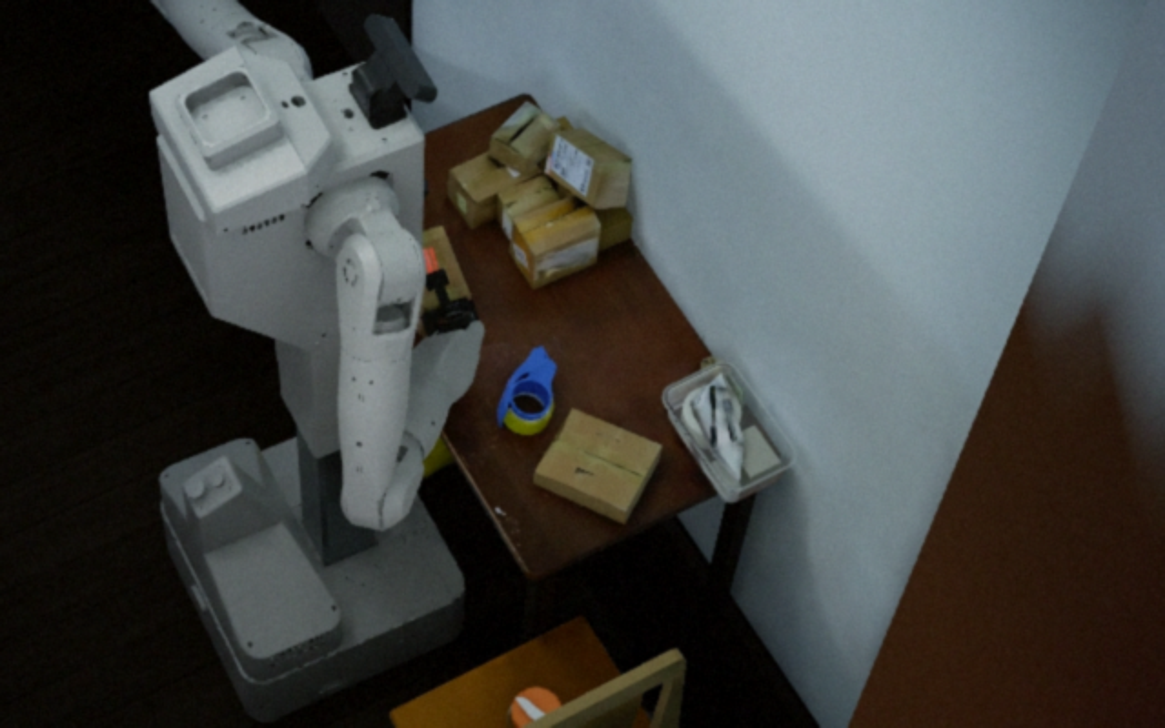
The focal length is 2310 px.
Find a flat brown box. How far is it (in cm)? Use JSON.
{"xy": [594, 454], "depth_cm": 429.5}
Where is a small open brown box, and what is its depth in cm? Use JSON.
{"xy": [534, 139], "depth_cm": 454.8}
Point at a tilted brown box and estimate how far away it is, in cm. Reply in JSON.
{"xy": [596, 161], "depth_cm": 444.6}
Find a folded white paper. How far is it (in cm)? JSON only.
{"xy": [732, 457], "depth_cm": 429.8}
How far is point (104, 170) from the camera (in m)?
5.565
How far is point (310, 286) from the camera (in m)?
3.840
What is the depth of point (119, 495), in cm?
509.4
